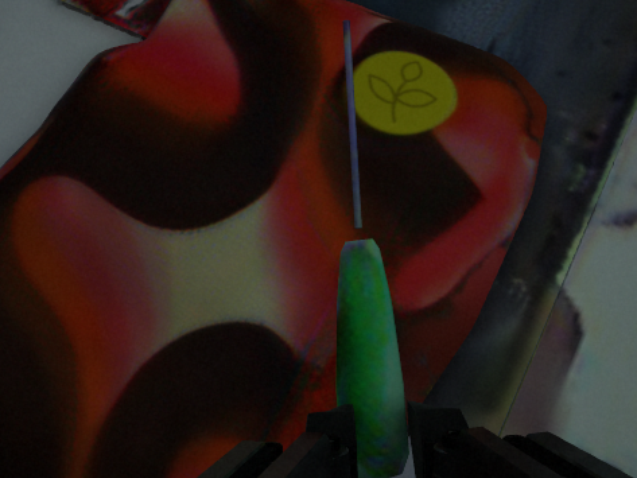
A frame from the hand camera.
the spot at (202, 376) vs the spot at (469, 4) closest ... the spot at (202, 376)
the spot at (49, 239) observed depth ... 0.316 metres
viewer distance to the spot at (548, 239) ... 0.329 metres
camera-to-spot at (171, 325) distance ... 0.301 metres
